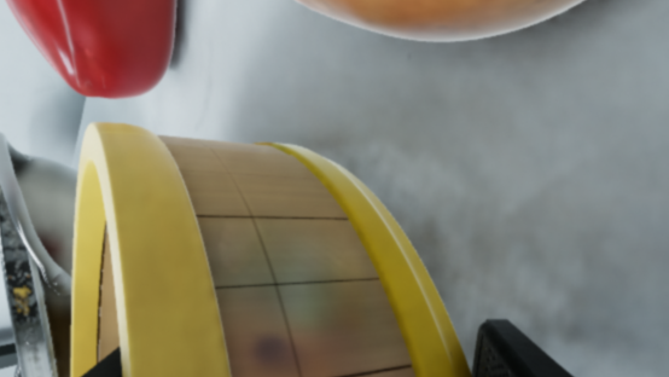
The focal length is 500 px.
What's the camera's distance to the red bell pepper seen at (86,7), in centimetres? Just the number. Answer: 22.3
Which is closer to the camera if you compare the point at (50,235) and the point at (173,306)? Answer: point at (173,306)
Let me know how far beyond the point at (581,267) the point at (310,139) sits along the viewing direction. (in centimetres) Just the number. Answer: 7.5
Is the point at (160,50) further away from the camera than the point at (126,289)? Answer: yes
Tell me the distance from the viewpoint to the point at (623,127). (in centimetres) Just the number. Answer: 9.7
